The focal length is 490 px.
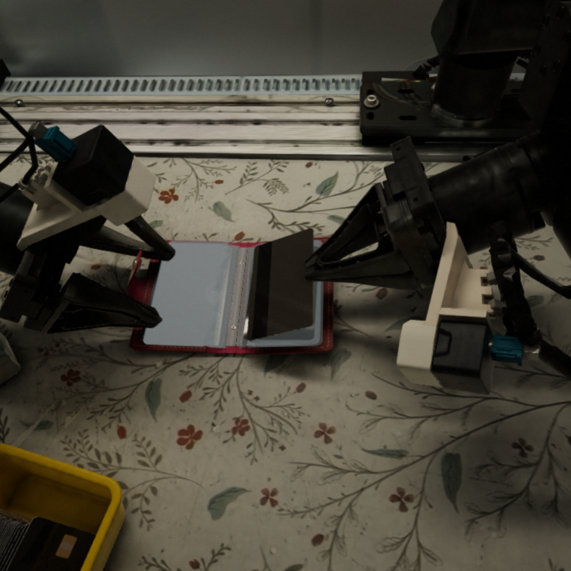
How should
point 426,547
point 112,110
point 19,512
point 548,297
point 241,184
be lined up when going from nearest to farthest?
1. point 426,547
2. point 19,512
3. point 548,297
4. point 241,184
5. point 112,110

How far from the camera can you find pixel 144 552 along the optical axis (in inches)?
11.84

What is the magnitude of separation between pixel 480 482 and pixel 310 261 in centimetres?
18.3

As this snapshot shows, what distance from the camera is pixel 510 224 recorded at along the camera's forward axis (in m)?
0.288

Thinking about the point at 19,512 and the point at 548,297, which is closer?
the point at 19,512

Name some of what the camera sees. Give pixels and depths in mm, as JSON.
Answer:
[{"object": "dark card", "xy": [282, 285], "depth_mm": 361}]

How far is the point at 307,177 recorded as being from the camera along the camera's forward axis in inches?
18.21

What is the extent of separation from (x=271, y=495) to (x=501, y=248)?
0.206m

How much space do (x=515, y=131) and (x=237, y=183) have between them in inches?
10.38

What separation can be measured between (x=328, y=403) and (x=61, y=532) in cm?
18.1

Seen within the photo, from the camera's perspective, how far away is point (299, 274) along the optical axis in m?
0.357

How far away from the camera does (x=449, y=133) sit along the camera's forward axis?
460 millimetres

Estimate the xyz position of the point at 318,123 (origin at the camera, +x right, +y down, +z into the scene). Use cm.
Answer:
(3.5, -17.0, 50.9)

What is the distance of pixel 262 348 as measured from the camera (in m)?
0.364

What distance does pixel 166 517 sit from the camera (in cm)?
31.1

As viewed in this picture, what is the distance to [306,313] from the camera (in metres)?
0.336

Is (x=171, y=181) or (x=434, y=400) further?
(x=171, y=181)

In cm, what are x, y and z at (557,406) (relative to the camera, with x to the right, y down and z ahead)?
(18.6, 8.3, 33.2)
